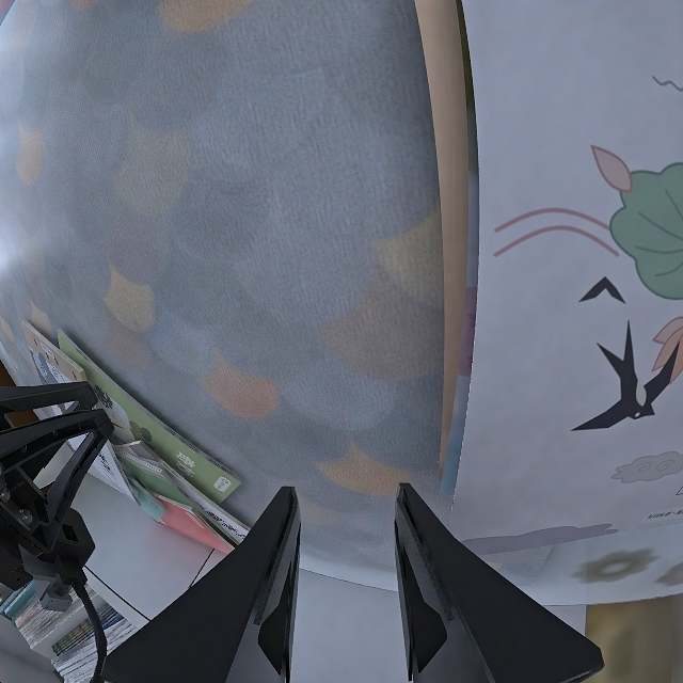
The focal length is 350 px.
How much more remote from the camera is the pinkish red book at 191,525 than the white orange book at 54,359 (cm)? 10.0
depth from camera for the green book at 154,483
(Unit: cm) 35.0
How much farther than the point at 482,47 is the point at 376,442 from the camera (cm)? 14.0
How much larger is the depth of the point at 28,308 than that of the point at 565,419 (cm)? 20.0
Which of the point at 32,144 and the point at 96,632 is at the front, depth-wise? point at 96,632
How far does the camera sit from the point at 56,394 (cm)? 14.8
